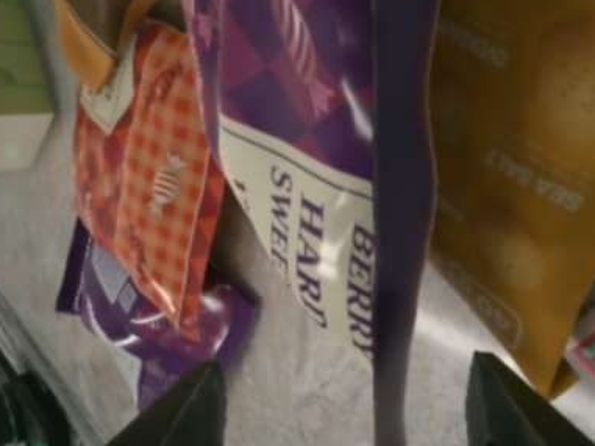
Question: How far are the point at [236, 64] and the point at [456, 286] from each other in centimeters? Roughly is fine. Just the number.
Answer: 7

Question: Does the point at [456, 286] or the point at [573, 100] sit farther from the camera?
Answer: point at [456, 286]

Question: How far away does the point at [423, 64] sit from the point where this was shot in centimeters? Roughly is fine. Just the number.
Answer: 7

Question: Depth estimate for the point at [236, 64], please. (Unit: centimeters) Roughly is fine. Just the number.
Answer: 12

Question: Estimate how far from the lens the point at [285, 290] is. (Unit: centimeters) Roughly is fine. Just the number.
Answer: 24

